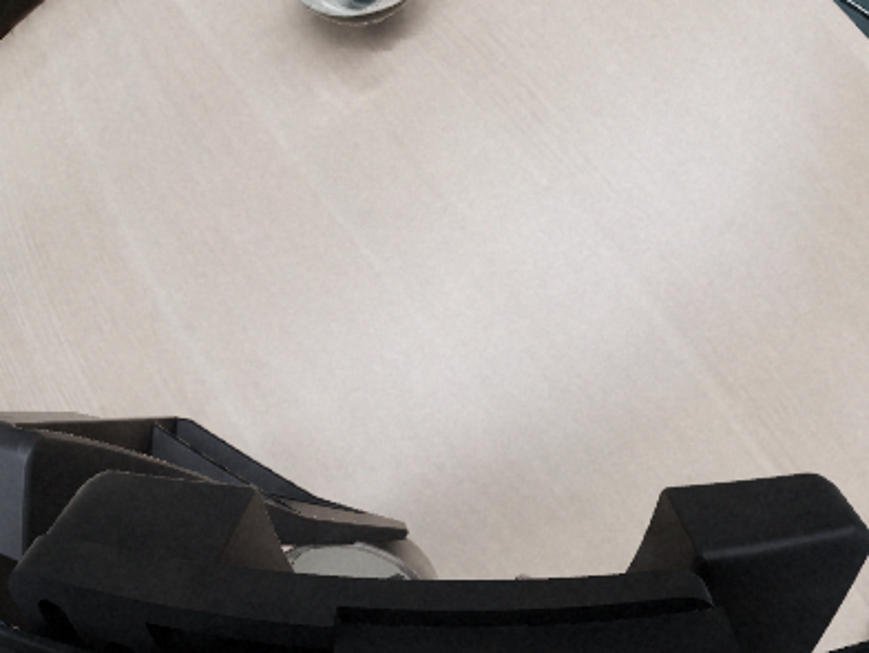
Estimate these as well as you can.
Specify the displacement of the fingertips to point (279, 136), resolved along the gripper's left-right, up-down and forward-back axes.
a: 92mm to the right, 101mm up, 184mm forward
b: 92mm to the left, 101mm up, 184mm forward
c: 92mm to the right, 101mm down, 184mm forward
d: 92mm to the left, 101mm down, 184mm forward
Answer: b
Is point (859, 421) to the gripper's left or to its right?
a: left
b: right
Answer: b
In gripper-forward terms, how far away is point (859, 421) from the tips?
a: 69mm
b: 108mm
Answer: b
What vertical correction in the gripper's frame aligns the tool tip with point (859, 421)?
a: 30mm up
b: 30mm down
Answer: b
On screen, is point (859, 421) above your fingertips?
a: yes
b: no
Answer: a
